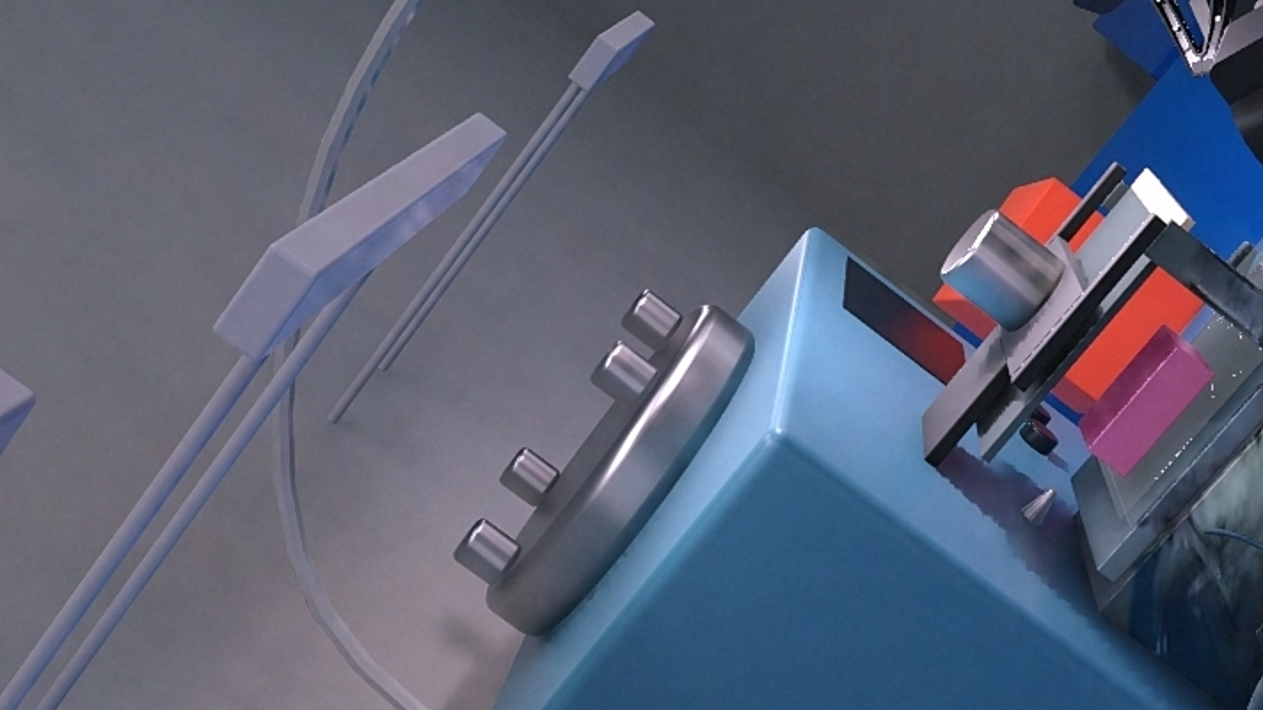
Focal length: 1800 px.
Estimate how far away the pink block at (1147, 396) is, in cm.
94.3
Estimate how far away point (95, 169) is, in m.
1.413
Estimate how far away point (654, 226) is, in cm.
242.1
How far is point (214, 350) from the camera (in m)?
1.298
